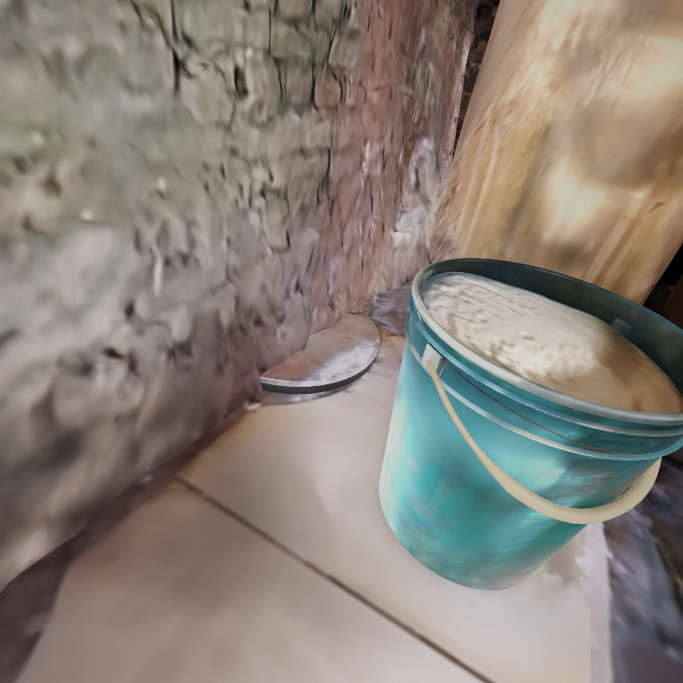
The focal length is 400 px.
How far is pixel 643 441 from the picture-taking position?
33.6 cm

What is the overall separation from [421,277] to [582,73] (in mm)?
629

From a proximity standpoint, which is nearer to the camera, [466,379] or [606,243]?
[466,379]

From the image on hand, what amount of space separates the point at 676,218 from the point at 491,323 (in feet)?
2.299

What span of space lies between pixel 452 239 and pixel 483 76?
39.2 cm

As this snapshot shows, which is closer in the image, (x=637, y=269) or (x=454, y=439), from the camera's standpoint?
(x=454, y=439)

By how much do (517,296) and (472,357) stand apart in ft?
0.861

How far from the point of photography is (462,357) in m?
0.364

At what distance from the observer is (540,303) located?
562mm

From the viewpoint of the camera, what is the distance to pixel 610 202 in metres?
0.831

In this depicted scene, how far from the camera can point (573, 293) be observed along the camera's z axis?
1.848 ft

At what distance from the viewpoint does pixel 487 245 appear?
1.003 metres

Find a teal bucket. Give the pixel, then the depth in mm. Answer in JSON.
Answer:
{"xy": [501, 525], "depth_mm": 430}

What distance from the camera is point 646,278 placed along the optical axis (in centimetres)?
94.5

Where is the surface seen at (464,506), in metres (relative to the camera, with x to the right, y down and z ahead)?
(0.135, 0.181, 0.438)

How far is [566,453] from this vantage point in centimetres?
35.0

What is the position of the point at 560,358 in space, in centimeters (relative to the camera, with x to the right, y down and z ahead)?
(25.3, 2.0, 46.2)

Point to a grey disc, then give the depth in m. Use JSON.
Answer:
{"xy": [347, 349], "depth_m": 0.887}

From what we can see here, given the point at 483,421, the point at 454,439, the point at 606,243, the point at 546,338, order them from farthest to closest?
the point at 606,243
the point at 546,338
the point at 454,439
the point at 483,421
